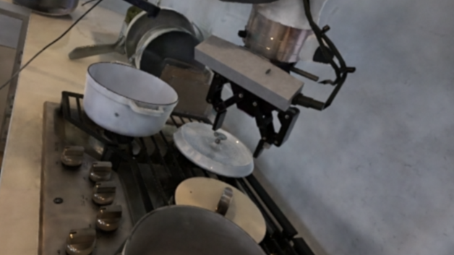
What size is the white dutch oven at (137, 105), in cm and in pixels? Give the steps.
Physical size ≈ 21.1 cm
Opposite edges: (86, 81), (167, 119)
Size in the image = √((167 − 86)² + (119 − 81)²) = 89 px
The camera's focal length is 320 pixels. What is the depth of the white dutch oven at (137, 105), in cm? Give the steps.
Distance from the camera = focal length × physical size ÷ size in the image = 320 × 21.1 ÷ 89 = 75.9 cm
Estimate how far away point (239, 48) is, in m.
0.388
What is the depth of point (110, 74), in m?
0.892
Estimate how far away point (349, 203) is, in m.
0.675
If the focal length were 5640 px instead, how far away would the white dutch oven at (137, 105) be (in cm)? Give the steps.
Distance from the camera = focal length × physical size ÷ size in the image = 5640 × 21.1 ÷ 89 = 1337.1 cm
